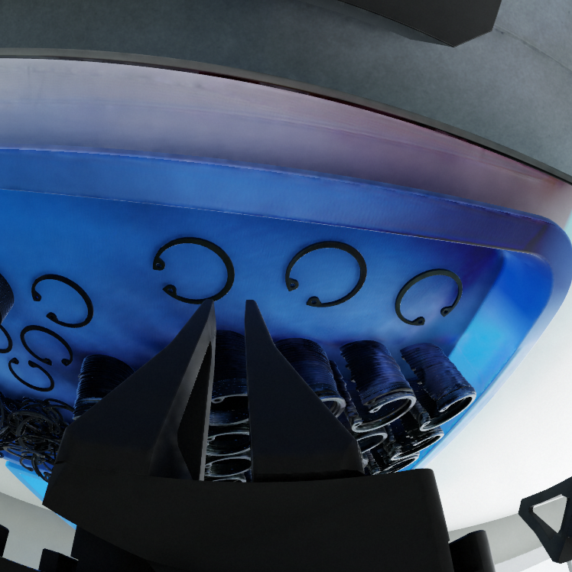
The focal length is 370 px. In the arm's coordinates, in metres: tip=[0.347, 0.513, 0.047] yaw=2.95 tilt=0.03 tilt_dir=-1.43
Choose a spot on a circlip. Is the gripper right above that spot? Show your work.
Circlip: pixel (229, 268)
Spot straight below the gripper: (235, 261)
Offset right in the image: about -0.003 m
Offset up in the image: about -0.002 m
Image right, in the arm's axes = (cos(yaw), sin(yaw)) = (cos(2.95), sin(2.95)) = (-0.982, 0.190)
Image up, in the arm's axes = (-sin(yaw), cos(yaw)) = (-0.190, -0.982)
Move = offset right * image right + offset up * image up = -0.003 * (-0.982, 0.190) + (-0.002) * (-0.190, -0.982) = (0.003, 0.001) m
Goal = tip + move = (0.347, 0.513) + (0.003, 0.001) = (0.350, 0.514) m
Length of the move = sqrt(0.003^2 + 0.001^2) = 0.003 m
Lined up (within 0.02 m)? 0.003 < 0.02, so yes
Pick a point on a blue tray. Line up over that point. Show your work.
Blue tray: pixel (28, 193)
Spot straight below the gripper: (235, 261)
Offset right in the image: about -0.090 m
Offset up in the image: about 0.035 m
Image right, in the arm's axes = (cos(yaw), sin(yaw)) = (cos(2.95), sin(2.95)) = (-0.982, 0.190)
Image up, in the arm's axes = (-sin(yaw), cos(yaw)) = (-0.190, -0.982)
Move = offset right * image right + offset up * image up = -0.090 * (-0.982, 0.190) + 0.035 * (-0.190, -0.982) = (0.082, -0.051) m
Goal = tip + move = (0.347, 0.513) + (0.082, -0.051) = (0.429, 0.462) m
Length of the move = sqrt(0.082^2 + (-0.051)^2) = 0.097 m
Already lined up (within 0.02 m)? 0.097 >= 0.02, so no
